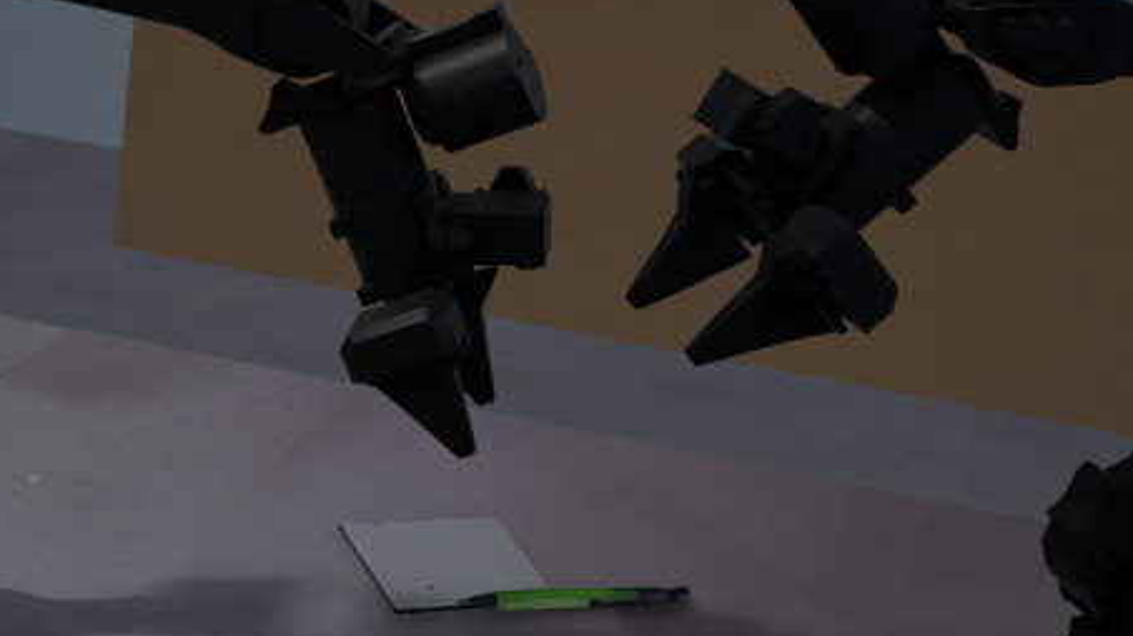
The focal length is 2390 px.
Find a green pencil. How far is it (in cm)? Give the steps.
Position in the image: (530, 597)
Edges: (456, 600), (689, 595)
Apparent span = sqrt((689 - 456)^2 + (600 - 595)^2) = 233 px
True span ≈ 15.4 cm
Depth = focal length * true span / apparent span = 2390 * 15.4 / 233 = 158.0 cm
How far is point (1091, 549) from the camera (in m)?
1.367
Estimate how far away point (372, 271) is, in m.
1.313
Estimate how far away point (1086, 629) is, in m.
1.415
